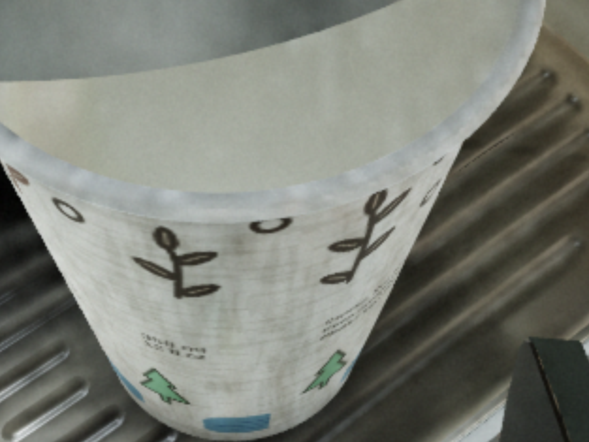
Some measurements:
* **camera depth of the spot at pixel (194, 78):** 21.9 cm
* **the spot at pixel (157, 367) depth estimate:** 18.8 cm
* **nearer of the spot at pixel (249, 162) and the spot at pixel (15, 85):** the spot at pixel (15, 85)
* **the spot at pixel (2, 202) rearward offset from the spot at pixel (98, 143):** 4.4 cm
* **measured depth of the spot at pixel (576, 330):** 24.7 cm
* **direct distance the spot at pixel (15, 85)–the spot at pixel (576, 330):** 14.2 cm
